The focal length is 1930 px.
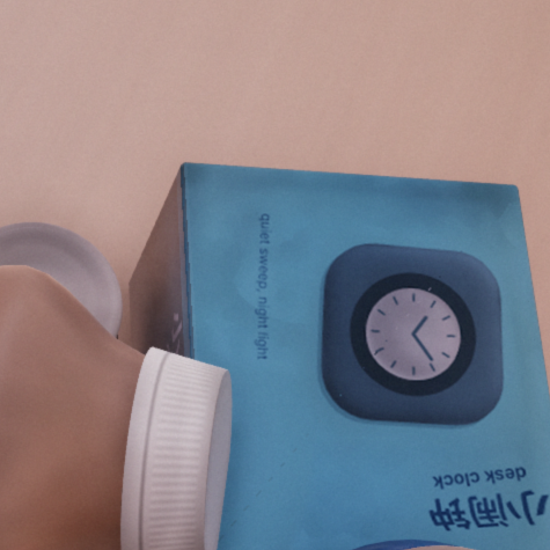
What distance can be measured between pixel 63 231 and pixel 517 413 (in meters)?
0.107

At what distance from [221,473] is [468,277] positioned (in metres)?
0.075

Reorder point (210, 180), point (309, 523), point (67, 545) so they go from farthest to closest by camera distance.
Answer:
point (210, 180), point (309, 523), point (67, 545)

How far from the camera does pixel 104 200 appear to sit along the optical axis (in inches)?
18.24

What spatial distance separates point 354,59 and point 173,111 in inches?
2.03

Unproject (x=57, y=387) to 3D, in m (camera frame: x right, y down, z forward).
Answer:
(-0.038, 0.020, 0.338)

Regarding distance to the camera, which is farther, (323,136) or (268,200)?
(323,136)

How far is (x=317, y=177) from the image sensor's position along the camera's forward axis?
405 mm

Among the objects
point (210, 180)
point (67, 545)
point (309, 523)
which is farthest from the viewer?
point (210, 180)

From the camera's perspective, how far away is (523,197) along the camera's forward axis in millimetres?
492

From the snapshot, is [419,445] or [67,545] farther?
[419,445]

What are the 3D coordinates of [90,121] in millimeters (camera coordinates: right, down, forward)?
(-45, -37, 471)

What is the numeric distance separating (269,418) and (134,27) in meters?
0.141

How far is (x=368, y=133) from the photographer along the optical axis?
48.8 centimetres

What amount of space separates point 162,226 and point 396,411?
2.66 inches

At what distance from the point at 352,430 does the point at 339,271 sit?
0.034 meters

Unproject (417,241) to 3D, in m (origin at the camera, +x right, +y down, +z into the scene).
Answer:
(0.030, -0.007, 0.404)

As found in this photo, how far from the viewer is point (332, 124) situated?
0.487m

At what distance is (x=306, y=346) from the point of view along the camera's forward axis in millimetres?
389

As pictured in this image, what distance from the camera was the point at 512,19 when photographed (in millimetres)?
513

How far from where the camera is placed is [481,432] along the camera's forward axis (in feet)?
1.282

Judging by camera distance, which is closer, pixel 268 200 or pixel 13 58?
pixel 268 200

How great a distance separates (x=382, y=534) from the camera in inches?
14.84
